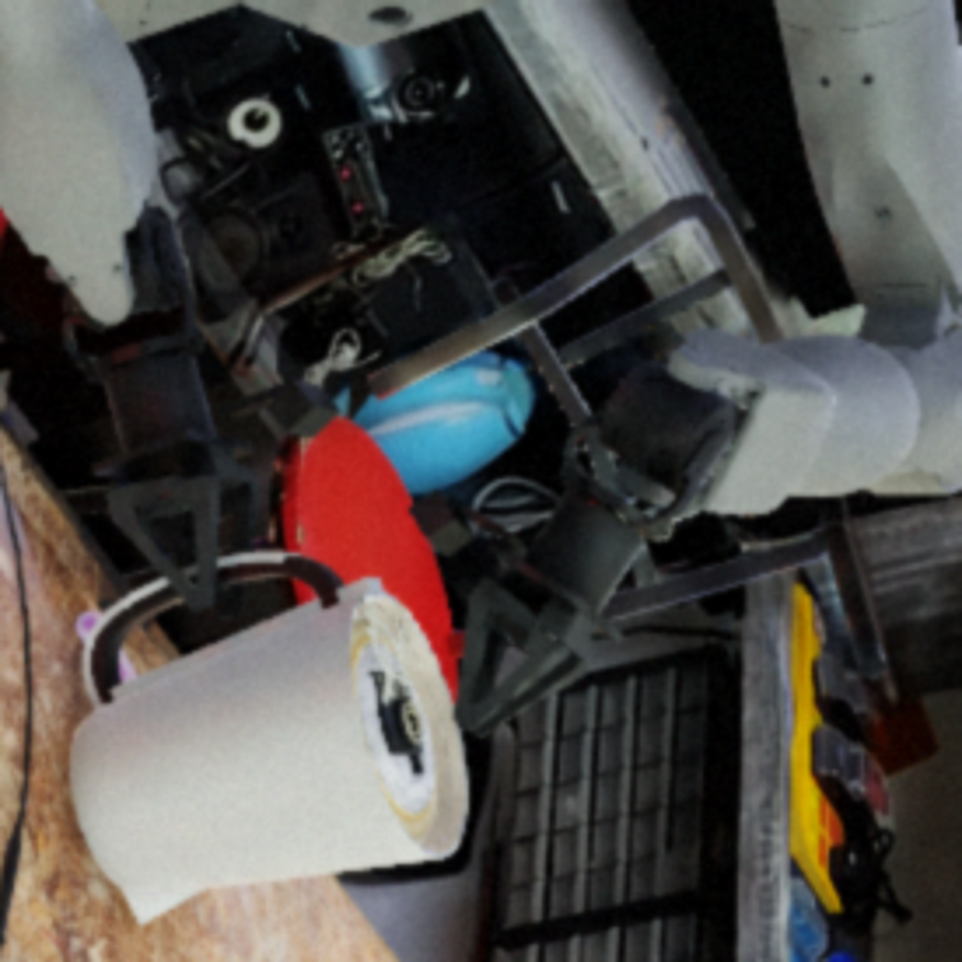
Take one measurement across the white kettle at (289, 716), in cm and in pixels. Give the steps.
Actual size ≈ 23.7 cm
Edge pixels: (70, 763), (447, 684)
Size in the image = √((447 - 70)² + (763 - 684)²) = 385 px
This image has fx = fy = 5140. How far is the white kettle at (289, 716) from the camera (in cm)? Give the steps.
Distance = focal length · actual size / size in the image = 5140 · 23.7 / 385 = 316.4 cm
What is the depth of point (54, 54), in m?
3.04
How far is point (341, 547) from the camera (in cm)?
436.7
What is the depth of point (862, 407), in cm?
327.7
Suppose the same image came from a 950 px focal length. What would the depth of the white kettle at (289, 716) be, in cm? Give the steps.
Distance = focal length · actual size / size in the image = 950 · 23.7 / 385 = 58.5 cm
